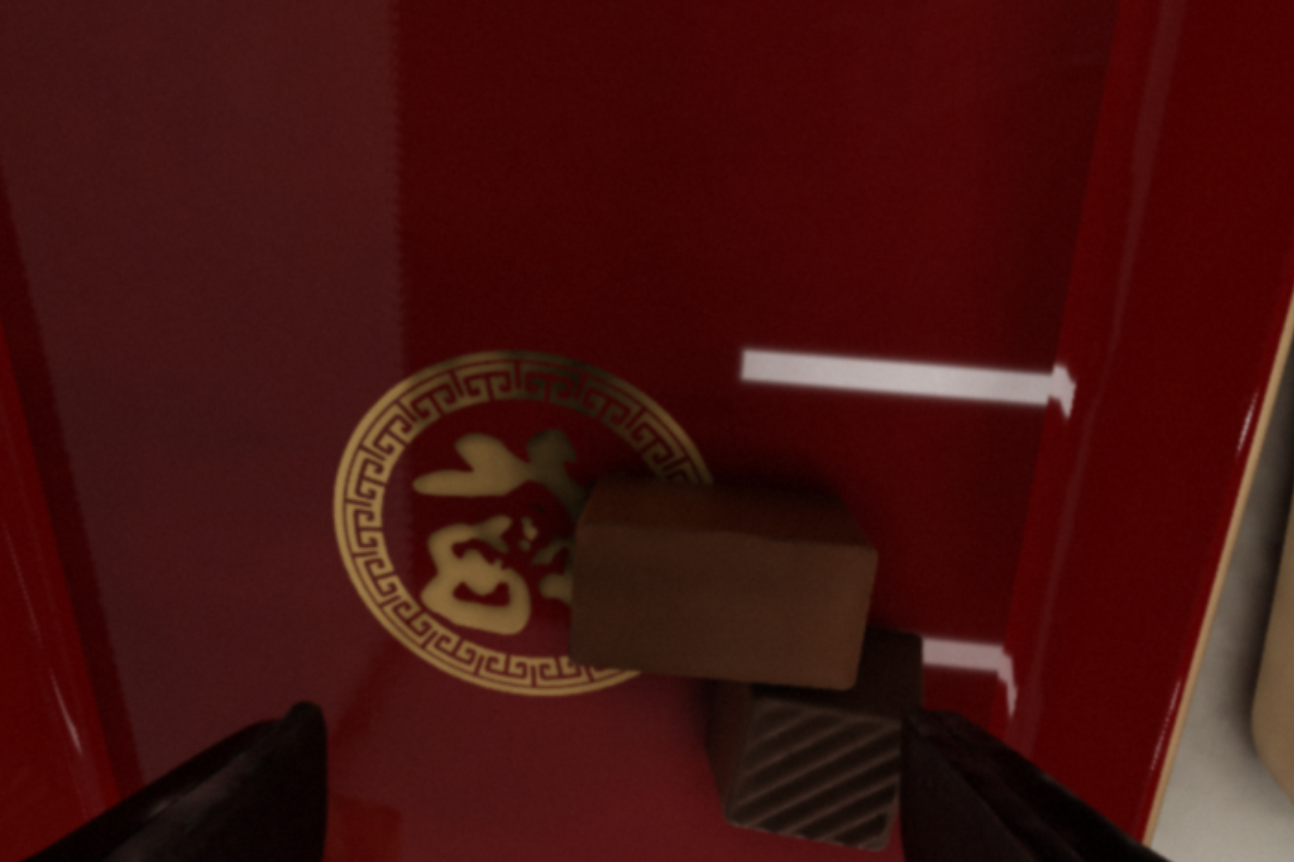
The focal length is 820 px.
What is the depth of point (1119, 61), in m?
0.09
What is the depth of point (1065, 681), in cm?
11.2
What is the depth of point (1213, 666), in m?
0.12
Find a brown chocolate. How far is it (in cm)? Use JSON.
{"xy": [727, 544], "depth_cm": 9.8}
